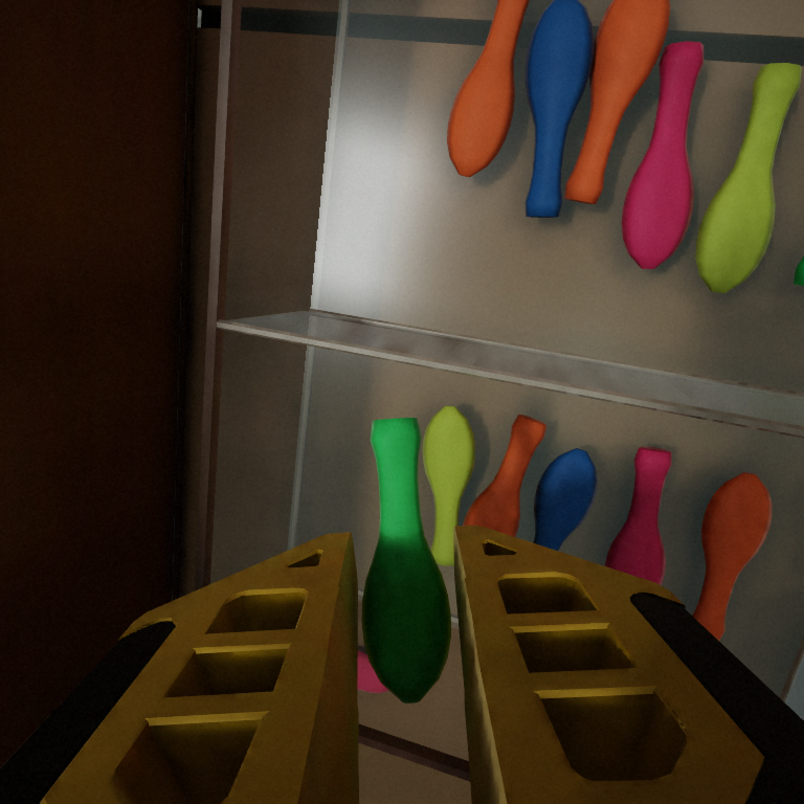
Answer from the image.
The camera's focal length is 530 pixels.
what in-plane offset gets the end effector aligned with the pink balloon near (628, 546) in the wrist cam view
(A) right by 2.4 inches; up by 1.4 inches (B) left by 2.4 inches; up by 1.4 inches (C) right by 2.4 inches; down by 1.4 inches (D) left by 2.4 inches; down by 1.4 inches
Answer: (C) right by 2.4 inches; down by 1.4 inches
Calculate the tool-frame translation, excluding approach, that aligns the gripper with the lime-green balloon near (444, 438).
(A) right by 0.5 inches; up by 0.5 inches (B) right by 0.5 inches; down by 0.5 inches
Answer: (B) right by 0.5 inches; down by 0.5 inches
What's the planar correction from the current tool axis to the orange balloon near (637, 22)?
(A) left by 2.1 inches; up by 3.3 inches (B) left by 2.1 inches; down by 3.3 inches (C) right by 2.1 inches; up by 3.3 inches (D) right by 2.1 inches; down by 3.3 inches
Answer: (C) right by 2.1 inches; up by 3.3 inches
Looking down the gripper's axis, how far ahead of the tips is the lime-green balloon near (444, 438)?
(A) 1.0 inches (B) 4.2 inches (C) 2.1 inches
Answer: (C) 2.1 inches
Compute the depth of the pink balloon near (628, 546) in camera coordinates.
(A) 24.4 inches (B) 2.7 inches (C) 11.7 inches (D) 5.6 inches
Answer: (D) 5.6 inches
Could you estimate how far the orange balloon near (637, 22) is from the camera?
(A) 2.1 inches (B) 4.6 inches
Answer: (B) 4.6 inches
